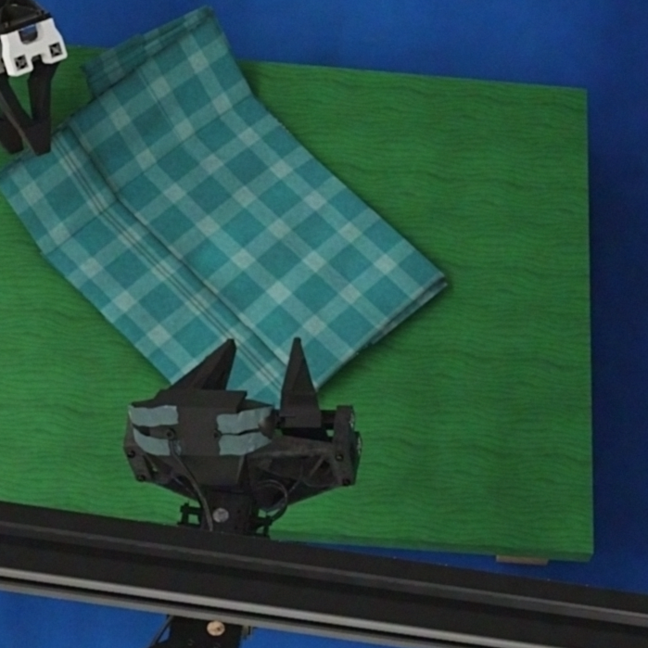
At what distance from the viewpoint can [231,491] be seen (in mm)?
1346

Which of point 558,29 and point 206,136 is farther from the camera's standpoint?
point 558,29

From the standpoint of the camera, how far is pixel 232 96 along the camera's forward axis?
1.744 m

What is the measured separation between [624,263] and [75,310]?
1.577ft

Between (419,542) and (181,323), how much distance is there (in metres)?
0.252

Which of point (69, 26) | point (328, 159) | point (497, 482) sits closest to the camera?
point (497, 482)

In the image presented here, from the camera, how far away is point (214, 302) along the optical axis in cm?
166.3

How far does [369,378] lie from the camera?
1.657 meters

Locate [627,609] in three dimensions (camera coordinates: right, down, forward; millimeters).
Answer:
(85, 80, 597)

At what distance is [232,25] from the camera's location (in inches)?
74.62

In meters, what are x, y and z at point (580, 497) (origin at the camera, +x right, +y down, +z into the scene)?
(0.196, 0.133, 1.628)

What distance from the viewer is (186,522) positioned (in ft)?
4.382

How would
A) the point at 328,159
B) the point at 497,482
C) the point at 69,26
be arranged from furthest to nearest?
the point at 69,26 → the point at 328,159 → the point at 497,482

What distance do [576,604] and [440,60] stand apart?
52.73 inches

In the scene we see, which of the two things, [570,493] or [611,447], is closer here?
[570,493]

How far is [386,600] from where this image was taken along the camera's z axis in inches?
23.31

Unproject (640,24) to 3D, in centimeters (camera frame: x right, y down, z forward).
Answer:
(28.7, -27.2, 193.4)

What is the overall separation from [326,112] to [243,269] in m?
0.169

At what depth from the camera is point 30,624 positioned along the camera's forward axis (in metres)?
1.635

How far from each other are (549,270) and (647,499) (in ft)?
0.665

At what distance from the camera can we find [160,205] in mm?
1699

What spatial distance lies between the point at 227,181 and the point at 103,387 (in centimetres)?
20.4

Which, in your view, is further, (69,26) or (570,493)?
(69,26)
